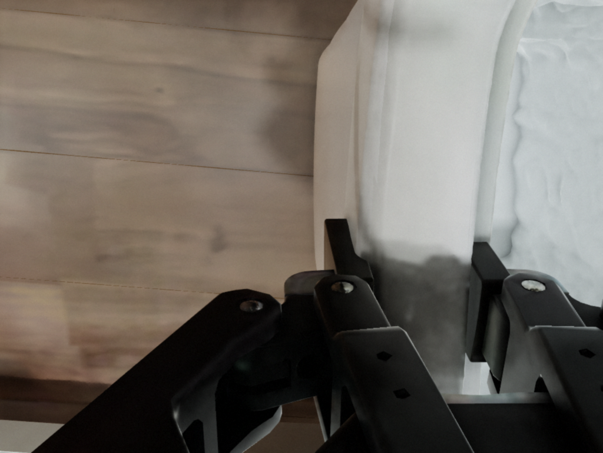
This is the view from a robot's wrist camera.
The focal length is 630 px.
In the actual world, pixel (x=431, y=87) is how far from pixel (x=361, y=240)? (Unit: inches) Reply in plain English. -> Roughly 1.5 inches in a straight line.
What's the camera depth reading for pixel (x=361, y=240)? (Unit: inches) Reply in plain English. -> Roughly 5.8 inches from the viewpoint.
Pixel (x=431, y=87) is it farther from camera than pixel (x=59, y=356)? -> No.
Pixel (x=111, y=208) — depth? (Unit: inches) Reply in plain English. -> I'd estimate 28.5 inches.
